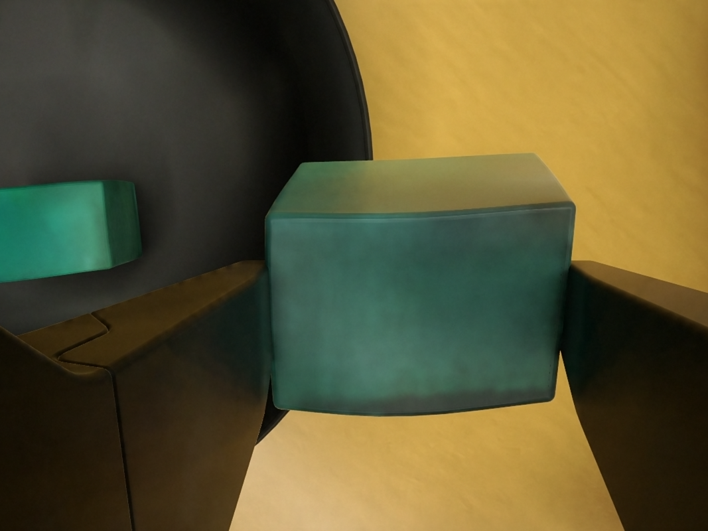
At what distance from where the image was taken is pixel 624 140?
0.764 feet

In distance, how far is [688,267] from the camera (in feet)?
0.790

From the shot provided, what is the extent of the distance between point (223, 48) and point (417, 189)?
0.130 meters

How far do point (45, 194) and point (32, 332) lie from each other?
0.146 meters

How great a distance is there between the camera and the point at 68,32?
0.222 m

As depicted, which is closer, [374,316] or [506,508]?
[374,316]

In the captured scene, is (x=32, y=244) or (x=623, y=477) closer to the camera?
(x=623, y=477)

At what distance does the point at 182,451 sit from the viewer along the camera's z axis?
2.76 inches

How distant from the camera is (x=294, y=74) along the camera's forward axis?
21.0cm

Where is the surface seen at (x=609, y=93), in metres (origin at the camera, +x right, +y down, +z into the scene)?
(0.077, -0.051, 0.230)

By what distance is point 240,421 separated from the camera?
0.286 ft

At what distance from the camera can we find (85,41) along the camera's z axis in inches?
8.79

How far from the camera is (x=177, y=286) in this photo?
0.086 meters

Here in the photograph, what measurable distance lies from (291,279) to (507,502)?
0.608 feet

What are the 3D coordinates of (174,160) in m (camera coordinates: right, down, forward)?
(-0.053, -0.031, 0.231)

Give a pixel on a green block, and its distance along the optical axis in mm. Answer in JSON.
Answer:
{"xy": [421, 255], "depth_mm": 99}

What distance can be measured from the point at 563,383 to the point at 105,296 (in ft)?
0.480

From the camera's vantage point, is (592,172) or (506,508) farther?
(506,508)
